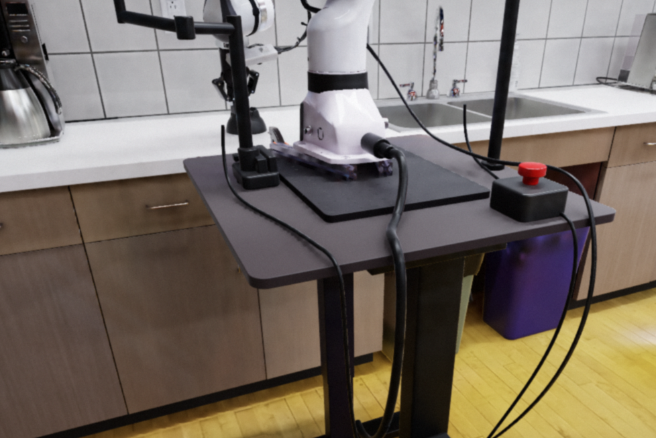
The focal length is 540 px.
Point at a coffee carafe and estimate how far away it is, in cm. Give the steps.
Location: (3, 89)
Edges: (19, 64), (22, 143)
Span in the image = sqrt((22 - 19)**2 + (143 - 64)**2) = 79 px
Actual span ~ 19.7 cm
Distance from the camera = focal length * actual span / span in the image = 540 * 19.7 / 79 = 134.7 cm
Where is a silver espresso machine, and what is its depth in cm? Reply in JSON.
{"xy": [650, 31], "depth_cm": 225.0}
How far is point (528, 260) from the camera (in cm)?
199.9
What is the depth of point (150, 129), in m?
1.659
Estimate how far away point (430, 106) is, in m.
2.115
